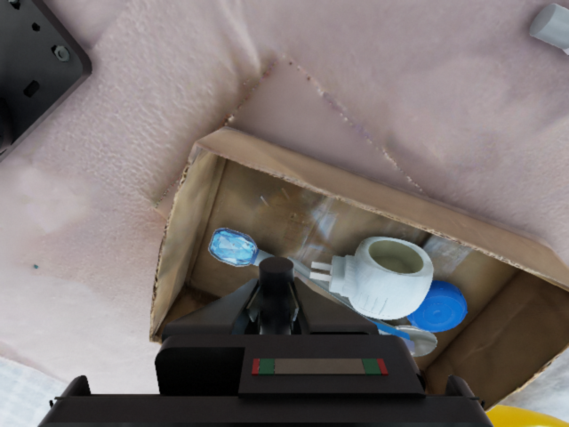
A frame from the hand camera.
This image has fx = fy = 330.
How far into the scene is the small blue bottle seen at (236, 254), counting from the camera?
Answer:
0.27m
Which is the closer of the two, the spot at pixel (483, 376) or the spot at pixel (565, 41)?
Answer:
The spot at pixel (565, 41)
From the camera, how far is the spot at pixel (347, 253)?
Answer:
0.27m
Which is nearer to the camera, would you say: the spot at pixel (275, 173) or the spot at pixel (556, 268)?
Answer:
The spot at pixel (275, 173)
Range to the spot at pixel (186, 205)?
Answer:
0.22m
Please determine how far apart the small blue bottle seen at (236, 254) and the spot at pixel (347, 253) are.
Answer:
0.09m
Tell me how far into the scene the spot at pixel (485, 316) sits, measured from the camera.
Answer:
0.28m
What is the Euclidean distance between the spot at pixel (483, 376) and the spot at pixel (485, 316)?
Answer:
0.05m
